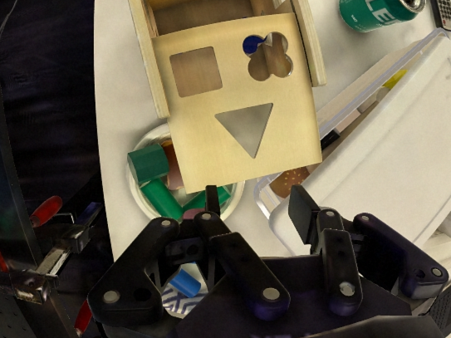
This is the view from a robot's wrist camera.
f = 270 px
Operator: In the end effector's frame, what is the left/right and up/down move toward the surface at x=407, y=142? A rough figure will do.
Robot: right: 7 inches; up: 1 inch
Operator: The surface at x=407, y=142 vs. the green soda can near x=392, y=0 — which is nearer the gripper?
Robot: the surface at x=407, y=142
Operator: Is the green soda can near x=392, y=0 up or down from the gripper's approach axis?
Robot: up
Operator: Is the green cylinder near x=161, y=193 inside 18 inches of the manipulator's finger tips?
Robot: yes
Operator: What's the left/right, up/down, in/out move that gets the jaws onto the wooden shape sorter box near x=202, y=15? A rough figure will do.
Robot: left: 1 inch; up: 6 inches; forward: 7 inches
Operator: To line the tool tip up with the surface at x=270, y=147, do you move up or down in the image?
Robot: up
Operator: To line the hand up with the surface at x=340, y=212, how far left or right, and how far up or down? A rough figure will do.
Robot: right: 4 inches; down: 2 inches
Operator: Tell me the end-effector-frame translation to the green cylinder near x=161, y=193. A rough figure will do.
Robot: left: 3 inches; down: 3 inches; forward: 6 inches
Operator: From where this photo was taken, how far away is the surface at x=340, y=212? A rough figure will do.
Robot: 10 inches
